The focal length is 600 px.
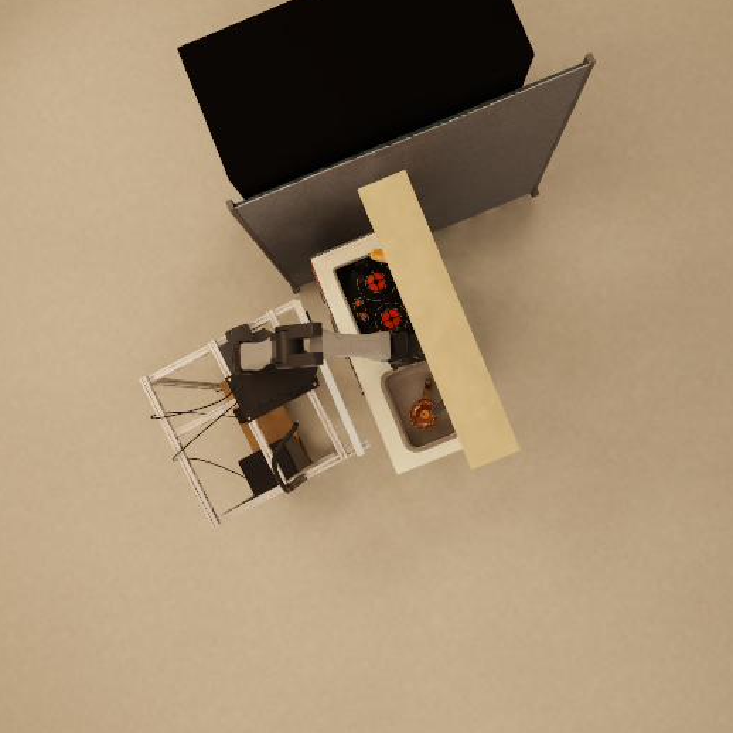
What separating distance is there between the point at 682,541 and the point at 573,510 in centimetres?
42.6

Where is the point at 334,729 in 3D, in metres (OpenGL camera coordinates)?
(-0.122, -1.401, -2.313)

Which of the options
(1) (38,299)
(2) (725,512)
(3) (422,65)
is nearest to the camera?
(3) (422,65)

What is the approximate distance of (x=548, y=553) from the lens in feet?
7.55

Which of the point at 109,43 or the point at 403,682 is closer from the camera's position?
the point at 403,682

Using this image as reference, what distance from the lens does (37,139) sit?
99.54 inches

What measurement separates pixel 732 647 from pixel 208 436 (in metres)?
2.17

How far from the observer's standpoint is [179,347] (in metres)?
2.44

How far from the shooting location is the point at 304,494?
2374 mm

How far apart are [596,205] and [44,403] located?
2342 mm

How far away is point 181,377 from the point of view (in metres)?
2.43

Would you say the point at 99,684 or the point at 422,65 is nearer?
the point at 422,65

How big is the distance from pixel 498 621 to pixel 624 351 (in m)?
1.15

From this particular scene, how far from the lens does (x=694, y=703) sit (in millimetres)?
2237

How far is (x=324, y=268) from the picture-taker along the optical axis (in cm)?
173.1

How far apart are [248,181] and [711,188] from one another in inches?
72.31

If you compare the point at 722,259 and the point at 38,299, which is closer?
the point at 722,259

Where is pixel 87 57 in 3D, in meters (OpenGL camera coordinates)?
(-1.153, 1.276, -2.536)

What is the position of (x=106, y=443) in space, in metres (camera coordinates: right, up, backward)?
(-1.039, -0.309, -2.435)

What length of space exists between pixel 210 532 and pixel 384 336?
4.635 feet

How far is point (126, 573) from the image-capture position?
7.871ft

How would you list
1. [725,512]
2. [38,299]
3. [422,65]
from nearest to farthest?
[422,65] → [725,512] → [38,299]

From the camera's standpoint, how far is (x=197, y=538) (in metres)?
2.39
